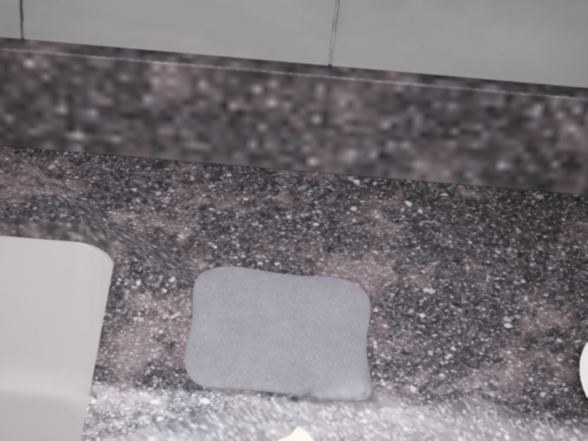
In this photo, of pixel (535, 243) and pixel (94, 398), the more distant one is pixel (535, 243).
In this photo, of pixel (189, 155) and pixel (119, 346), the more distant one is pixel (189, 155).
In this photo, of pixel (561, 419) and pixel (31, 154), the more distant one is pixel (31, 154).
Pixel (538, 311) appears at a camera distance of 113 cm.
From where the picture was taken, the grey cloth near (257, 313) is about 110 cm away.
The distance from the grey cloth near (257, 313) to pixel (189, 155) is 19 cm.
